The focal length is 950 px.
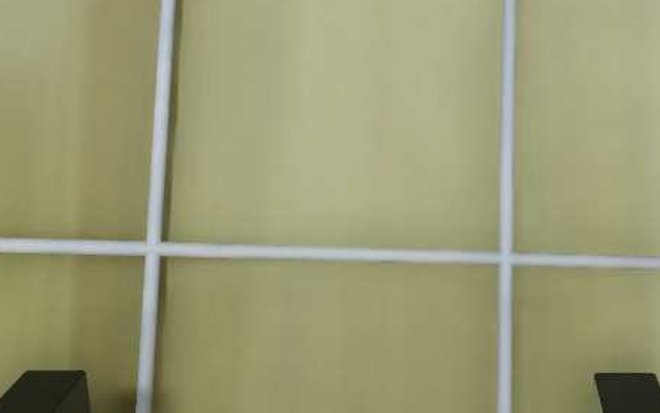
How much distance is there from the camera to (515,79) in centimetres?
13.6

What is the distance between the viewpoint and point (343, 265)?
0.454 ft

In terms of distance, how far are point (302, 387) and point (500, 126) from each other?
0.046 metres

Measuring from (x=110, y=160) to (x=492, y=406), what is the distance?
0.065m

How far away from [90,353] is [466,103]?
0.208ft

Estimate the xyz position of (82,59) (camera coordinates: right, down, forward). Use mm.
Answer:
(-36, -22, 146)

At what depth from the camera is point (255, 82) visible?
142 millimetres

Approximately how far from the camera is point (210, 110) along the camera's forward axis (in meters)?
0.142

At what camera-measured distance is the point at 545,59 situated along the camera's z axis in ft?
0.444

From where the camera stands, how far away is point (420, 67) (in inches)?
5.44

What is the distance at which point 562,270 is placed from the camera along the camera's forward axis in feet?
0.439

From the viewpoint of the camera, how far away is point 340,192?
5.47 inches

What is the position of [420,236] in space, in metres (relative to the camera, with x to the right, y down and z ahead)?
(0.013, 0.004, 0.137)

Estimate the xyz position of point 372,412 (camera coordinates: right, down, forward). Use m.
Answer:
(0.006, 0.028, 0.137)

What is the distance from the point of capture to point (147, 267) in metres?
0.140
